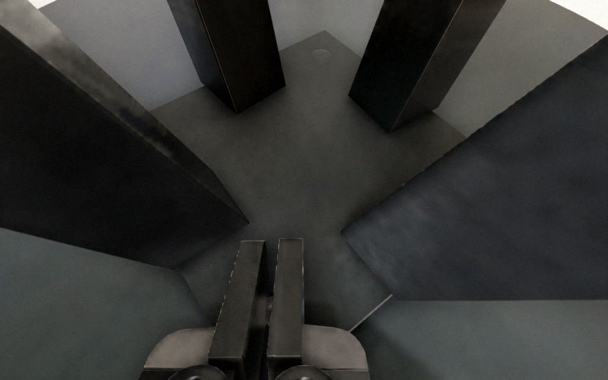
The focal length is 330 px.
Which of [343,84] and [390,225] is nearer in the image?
[390,225]

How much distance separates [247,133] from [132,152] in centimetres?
7.9

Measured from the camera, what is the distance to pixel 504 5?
0.219 meters

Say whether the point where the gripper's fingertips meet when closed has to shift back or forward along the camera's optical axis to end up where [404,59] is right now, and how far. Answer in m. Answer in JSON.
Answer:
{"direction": "forward", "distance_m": 0.026}

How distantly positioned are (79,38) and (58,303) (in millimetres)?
161

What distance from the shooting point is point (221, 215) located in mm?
103

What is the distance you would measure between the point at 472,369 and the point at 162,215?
10.7 centimetres

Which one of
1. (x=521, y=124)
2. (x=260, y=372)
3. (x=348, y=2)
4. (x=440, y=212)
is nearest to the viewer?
(x=521, y=124)

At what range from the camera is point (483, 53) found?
193mm

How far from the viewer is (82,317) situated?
0.116 metres

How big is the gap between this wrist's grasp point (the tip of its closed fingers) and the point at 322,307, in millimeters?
21

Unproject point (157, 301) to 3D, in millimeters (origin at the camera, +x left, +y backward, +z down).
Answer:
(52, -119, 40)

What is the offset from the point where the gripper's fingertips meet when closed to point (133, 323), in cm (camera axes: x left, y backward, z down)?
(5.0, -1.6, 2.3)

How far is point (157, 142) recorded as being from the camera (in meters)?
0.075

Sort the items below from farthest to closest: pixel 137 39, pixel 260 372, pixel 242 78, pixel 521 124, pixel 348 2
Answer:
pixel 348 2, pixel 137 39, pixel 242 78, pixel 260 372, pixel 521 124

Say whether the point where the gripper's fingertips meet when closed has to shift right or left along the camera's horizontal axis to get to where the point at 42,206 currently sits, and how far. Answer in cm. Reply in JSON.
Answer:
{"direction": "left", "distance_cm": 4.0}

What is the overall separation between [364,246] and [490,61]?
151mm

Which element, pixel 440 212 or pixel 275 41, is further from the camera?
pixel 275 41

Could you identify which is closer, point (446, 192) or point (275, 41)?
point (446, 192)

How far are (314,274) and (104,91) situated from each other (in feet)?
0.256

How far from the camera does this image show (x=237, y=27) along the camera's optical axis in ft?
0.418

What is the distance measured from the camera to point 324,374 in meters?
0.056

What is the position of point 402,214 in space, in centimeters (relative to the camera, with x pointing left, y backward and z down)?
(-2.3, -7.7, 0.6)

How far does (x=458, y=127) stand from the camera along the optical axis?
162mm

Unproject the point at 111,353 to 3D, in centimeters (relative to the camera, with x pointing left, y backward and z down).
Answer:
(6.4, -11.0, 5.4)

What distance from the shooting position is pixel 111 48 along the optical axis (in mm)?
194

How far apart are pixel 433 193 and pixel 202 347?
0.179 ft
